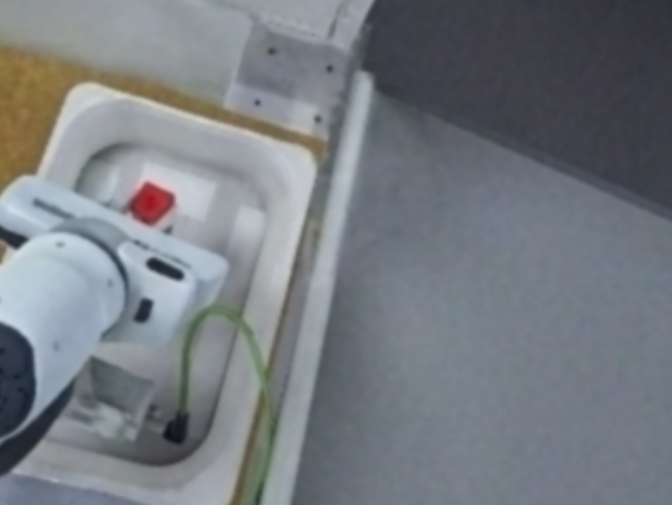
<question>Looking at this photo, what's the depth of point (x=375, y=43), in metres?</question>
<answer>2.144 m</answer>
<question>Distance of point (x=43, y=191) relative to point (x=573, y=277), in metres?</question>
<answer>0.882 m</answer>
<question>What depth would a depth sensor at the camera report for point (x=573, y=277), in metres?</question>
<answer>1.209 m</answer>
<question>Please identify which of point (x=510, y=429) and point (x=546, y=89) is nearest the camera.</question>
<answer>point (x=510, y=429)</answer>
<question>Is point (x=127, y=146) farther from the camera than point (x=294, y=489), or is it the other way around?</question>
<answer>point (x=294, y=489)</answer>
<question>Work out how far point (x=43, y=191) is from the camera's viewpoint. I need it in metres.</question>
<answer>0.607 m</answer>
<question>How far does point (x=546, y=89) sit from point (x=127, y=146), in metres?</question>
<answer>1.663 m</answer>
